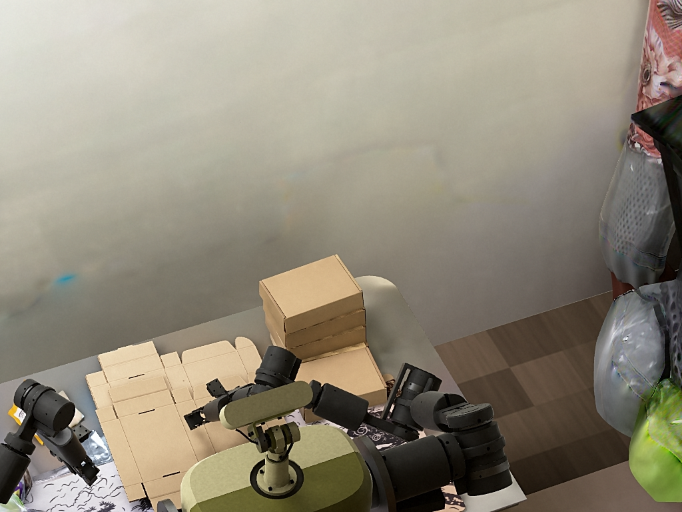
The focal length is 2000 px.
> Point column 194, row 503 and point column 139, row 33: which one is nearer to the camera?
a) point column 139, row 33 b) point column 194, row 503
b)
> Tell me how far into the scene the brown box near column 326, row 301 sits, measured from the camera.
a) 1.2 metres b) 2.2 metres c) 4.2 metres d) 7.9 metres
c)
> How far is the brown box near column 326, row 301 to the flat box blank near column 126, row 357?
a) 0.4 metres b) 1.5 metres c) 0.8 metres
a)
> Tell me how far it is between point column 190, row 310 and point column 139, row 33.
a) 0.3 metres b) 0.9 metres c) 0.5 metres d) 1.6 metres
b)
> distance from camera to the flat box blank near column 126, row 357?
a) 2.0 metres b) 4.3 metres c) 9.0 metres d) 1.0 metres
b)
> How far apart are point column 194, row 503 and point column 202, row 231 in real space, point to point?
a) 1.4 metres b) 0.7 metres
a)
